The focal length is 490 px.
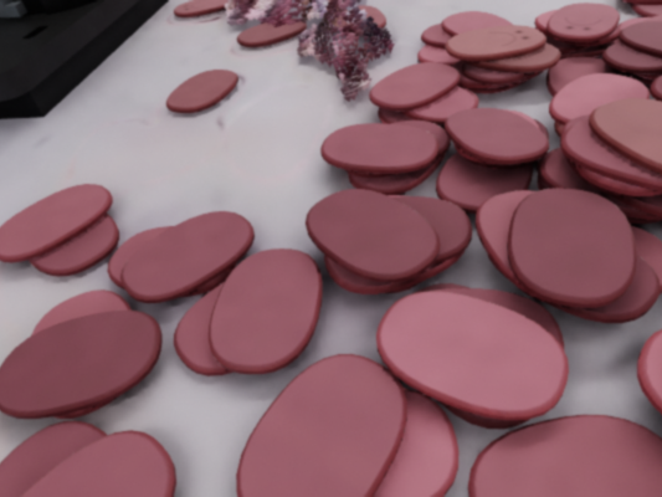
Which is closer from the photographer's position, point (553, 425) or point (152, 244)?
point (553, 425)

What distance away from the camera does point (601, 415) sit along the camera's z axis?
8.6 cm

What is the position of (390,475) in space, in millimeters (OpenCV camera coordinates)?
(10, 38, 82)

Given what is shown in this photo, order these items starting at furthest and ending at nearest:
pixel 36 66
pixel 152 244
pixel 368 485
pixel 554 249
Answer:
pixel 36 66 → pixel 152 244 → pixel 554 249 → pixel 368 485

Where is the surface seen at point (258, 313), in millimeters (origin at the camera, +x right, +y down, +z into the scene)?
(-16, 14, 108)

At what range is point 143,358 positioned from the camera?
0.336 feet

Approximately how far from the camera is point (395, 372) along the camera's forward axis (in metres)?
0.091

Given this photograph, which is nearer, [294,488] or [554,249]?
[294,488]

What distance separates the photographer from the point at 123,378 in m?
0.100

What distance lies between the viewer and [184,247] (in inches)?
4.99

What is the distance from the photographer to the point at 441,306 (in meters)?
0.100

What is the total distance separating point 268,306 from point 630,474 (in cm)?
7.2

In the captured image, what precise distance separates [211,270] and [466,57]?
0.383 feet

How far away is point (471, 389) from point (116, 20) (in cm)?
25.9

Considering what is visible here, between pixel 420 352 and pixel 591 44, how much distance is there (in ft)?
0.495

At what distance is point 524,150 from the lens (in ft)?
0.424

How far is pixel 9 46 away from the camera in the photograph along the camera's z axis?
20.7 centimetres

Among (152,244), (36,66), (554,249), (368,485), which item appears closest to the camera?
(368,485)

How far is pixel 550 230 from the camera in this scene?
0.105 meters

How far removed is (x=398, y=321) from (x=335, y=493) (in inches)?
1.34

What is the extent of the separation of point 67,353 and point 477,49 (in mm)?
158

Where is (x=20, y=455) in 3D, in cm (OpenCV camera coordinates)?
(-5.8, 3.9, 9.3)

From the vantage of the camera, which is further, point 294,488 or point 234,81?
point 234,81
